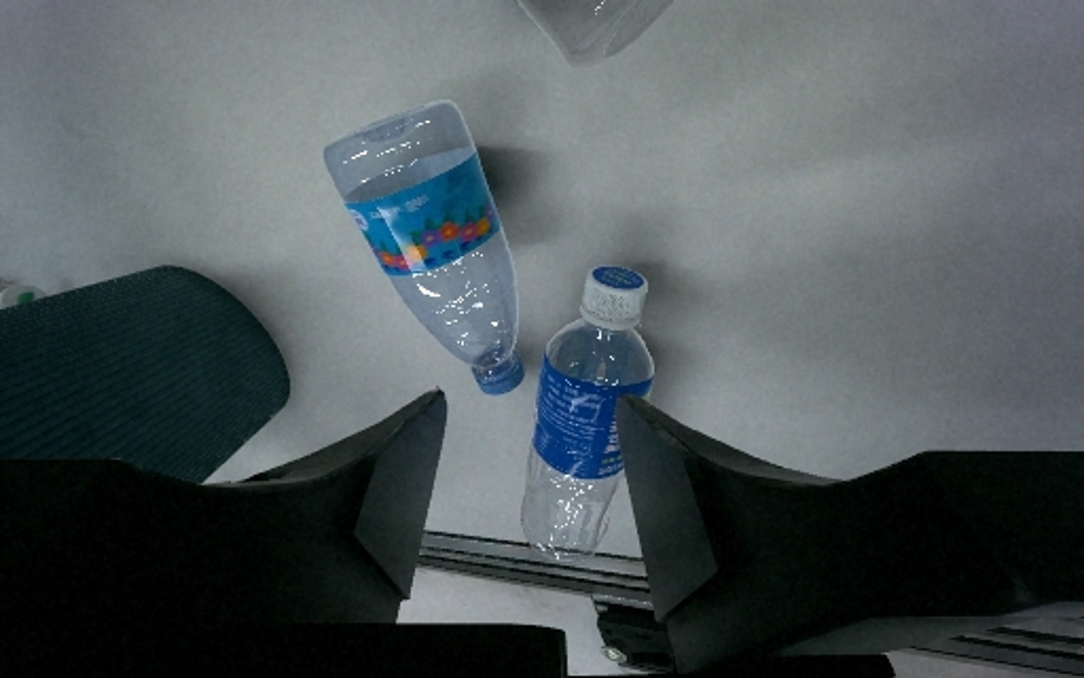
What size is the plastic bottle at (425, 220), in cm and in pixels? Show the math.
Real size ~ 14.9 cm
Opposite edges: (385, 118), (490, 383)
Apparent size = sqrt((490 - 385)**2 + (383 - 118)**2) = 285 px
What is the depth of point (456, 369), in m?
0.32
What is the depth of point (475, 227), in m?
0.20
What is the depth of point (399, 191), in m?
0.18
